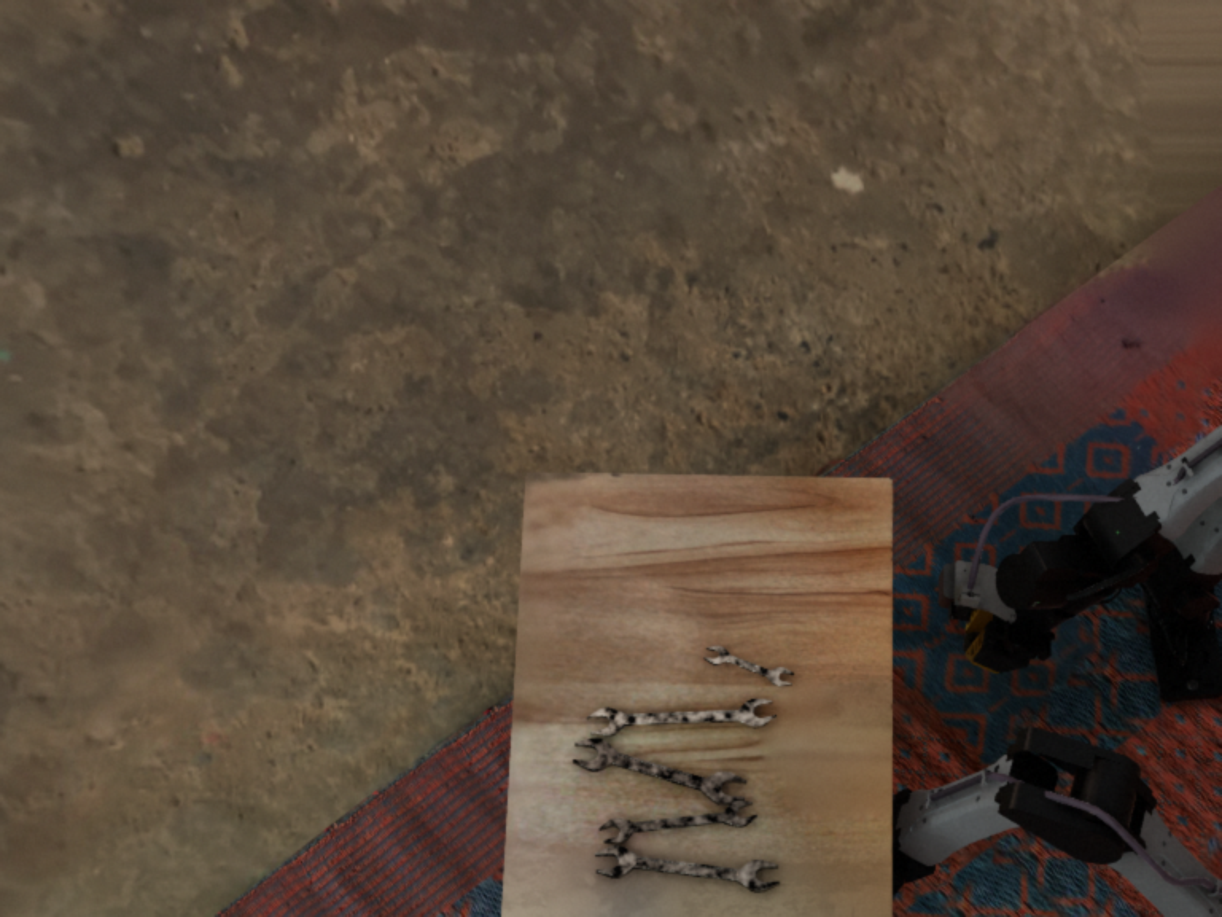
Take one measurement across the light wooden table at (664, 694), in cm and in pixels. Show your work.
Actual size ≈ 37.3 cm
Edge pixels: (514, 694), (892, 694)
Size in the image = 892 − 514 = 378 px
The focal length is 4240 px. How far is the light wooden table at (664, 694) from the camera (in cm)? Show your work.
Distance = focal length × actual size / size in the image = 4240 × 37.3 / 378 = 418.4 cm
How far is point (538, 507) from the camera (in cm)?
429.6
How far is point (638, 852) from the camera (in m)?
4.087
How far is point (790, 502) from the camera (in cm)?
429.1
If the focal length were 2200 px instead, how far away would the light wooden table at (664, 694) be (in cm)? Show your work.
Distance = focal length × actual size / size in the image = 2200 × 37.3 / 378 = 217.1 cm
